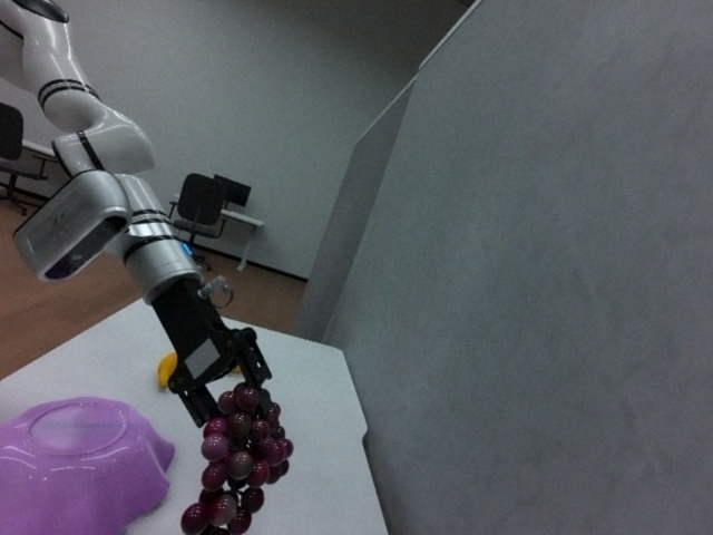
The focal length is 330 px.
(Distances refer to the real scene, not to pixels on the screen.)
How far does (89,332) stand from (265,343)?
1.272 feet

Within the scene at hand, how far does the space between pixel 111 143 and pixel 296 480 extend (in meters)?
0.503

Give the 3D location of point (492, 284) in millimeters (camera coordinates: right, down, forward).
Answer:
(193, 24, 472)

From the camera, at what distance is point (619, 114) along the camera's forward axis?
1.170 ft

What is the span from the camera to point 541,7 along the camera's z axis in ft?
1.885

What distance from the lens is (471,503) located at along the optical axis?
0.380 m

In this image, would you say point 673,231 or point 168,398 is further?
point 168,398

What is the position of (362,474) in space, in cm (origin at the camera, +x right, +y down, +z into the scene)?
(1.0, 34.6, 55.7)

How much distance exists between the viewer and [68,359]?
578mm

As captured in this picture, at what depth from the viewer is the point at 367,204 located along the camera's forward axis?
4.983 ft

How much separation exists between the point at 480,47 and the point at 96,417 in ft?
3.274

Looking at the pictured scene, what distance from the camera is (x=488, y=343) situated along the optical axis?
44.2 centimetres

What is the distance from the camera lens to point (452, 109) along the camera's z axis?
833 mm

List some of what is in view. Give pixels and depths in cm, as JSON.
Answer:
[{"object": "dark red grapes", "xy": [227, 429], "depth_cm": 26.1}]

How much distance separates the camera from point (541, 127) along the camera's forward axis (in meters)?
0.476

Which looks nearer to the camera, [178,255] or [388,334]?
[178,255]

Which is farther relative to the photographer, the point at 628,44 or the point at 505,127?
the point at 505,127

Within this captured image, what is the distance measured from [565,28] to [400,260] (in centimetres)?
53.5
